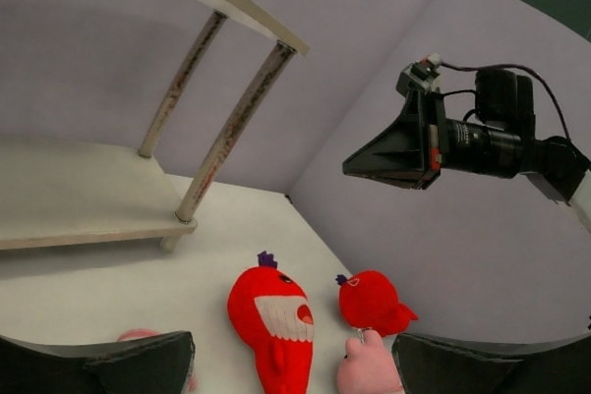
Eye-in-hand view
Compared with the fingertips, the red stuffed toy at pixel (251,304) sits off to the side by five centimetres to the left.
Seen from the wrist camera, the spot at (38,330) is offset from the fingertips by twenty-six centimetres to the left.
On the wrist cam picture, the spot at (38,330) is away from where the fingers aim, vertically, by eleven centimetres down.
